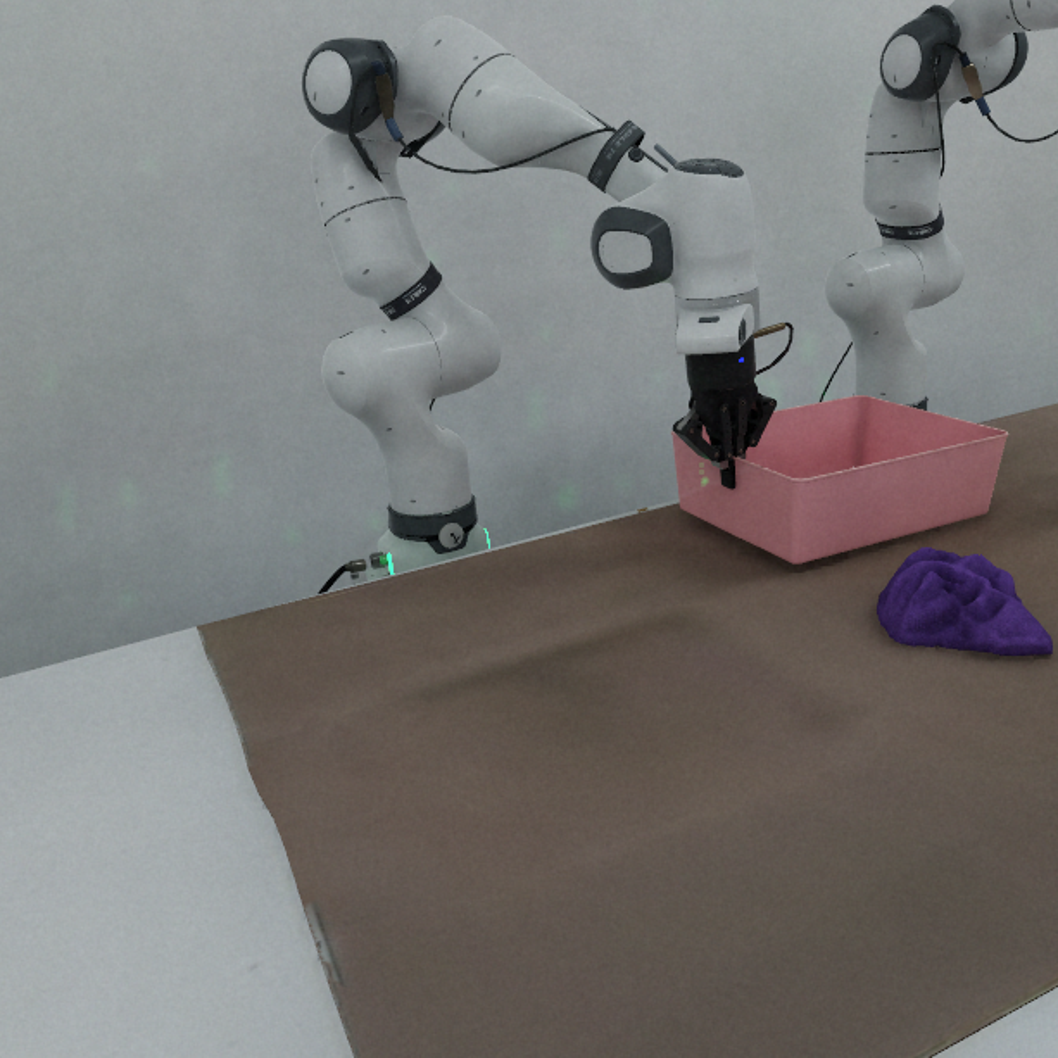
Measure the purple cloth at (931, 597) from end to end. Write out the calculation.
Actual size: about 13.7 cm
Edges: (880, 592), (1025, 607)
Apparent size = sqrt((1025 - 880)^2 + (607 - 592)^2) = 146 px
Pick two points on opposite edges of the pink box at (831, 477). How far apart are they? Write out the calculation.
Actual size: about 37.9 cm
Edges: (680, 507), (1004, 445)
Apparent size = sqrt((1004 - 680)^2 + (507 - 445)^2) = 330 px
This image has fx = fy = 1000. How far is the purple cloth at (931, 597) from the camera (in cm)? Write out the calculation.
Distance from the camera = focal length * actual size / apparent size = 1000 * 13.7 / 146 = 93.8 cm
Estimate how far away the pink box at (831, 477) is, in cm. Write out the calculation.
Distance from the camera = focal length * actual size / apparent size = 1000 * 37.9 / 330 = 114.8 cm
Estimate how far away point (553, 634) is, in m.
1.017
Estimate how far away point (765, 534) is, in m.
1.121
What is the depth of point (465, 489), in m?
1.327
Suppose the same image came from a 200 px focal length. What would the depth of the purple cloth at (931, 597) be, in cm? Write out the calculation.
Distance from the camera = focal length * actual size / apparent size = 200 * 13.7 / 146 = 18.8 cm
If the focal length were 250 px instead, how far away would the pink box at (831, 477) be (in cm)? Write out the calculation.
Distance from the camera = focal length * actual size / apparent size = 250 * 37.9 / 330 = 28.7 cm
